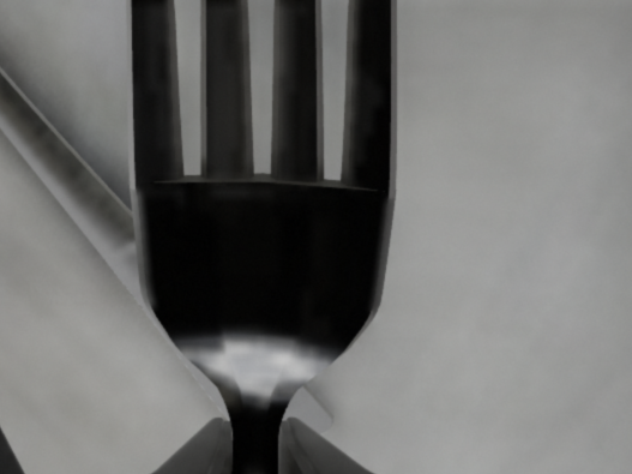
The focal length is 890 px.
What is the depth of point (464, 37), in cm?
16.3
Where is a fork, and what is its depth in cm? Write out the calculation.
Location: (290, 256)
Edges: (137, 259), (387, 259)
Apparent size = 387 - 137 = 250 px
Real size ~ 3.0 cm
Depth = focal length * real size / apparent size = 890 * 3.0 / 250 = 10.7 cm
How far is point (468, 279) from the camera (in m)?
0.190
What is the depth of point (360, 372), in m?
0.204
